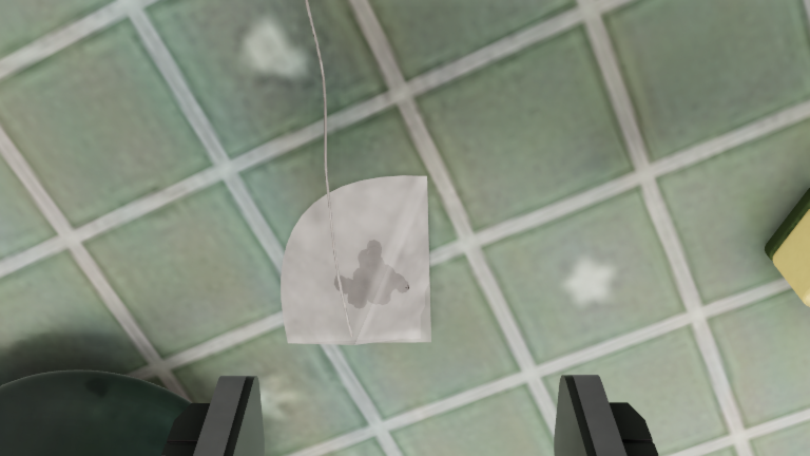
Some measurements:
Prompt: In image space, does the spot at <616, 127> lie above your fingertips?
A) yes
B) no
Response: A)

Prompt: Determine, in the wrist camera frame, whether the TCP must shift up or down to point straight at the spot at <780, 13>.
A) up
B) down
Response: A)

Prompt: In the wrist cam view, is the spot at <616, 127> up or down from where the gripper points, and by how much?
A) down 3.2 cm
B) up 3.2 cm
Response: B)

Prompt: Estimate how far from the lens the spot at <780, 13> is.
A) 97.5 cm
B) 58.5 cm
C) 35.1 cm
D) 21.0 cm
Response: D)

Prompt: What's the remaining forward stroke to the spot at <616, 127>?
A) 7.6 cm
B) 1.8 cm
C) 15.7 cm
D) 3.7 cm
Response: A)

